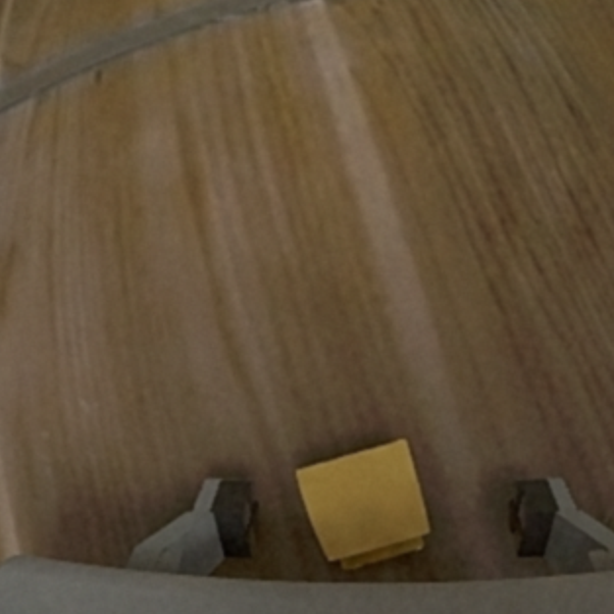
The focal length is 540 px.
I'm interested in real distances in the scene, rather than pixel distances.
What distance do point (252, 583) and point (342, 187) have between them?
14.4 centimetres

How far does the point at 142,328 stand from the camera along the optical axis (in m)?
0.195

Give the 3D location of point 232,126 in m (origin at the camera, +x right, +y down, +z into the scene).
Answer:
(-0.032, -0.075, 0.216)

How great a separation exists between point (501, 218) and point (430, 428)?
8.2 cm

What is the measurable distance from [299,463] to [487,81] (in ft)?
0.565

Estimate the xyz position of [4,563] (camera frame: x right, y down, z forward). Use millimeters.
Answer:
(-75, 58, 107)

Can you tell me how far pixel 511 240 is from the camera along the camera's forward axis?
18.7cm

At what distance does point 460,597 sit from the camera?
0.305 feet

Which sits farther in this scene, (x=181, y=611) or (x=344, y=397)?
(x=344, y=397)

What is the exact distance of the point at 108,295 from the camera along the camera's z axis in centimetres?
20.1

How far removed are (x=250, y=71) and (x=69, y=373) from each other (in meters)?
0.146

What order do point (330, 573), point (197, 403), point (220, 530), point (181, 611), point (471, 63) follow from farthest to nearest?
point (471, 63), point (197, 403), point (330, 573), point (220, 530), point (181, 611)

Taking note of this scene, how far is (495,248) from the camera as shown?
187mm

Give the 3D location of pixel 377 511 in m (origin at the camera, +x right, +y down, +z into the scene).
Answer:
(0.019, 0.056, 0.140)

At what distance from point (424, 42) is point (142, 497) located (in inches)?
8.59

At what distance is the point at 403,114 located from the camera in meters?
0.208

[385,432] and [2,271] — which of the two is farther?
[2,271]

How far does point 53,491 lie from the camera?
18.2 centimetres

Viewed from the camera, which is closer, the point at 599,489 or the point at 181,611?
the point at 181,611

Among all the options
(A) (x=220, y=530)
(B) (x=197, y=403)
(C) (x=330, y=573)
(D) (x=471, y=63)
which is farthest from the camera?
(D) (x=471, y=63)

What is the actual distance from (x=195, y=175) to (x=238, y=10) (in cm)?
9.6

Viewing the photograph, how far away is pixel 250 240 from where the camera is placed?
19.9 centimetres

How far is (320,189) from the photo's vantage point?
0.662 ft
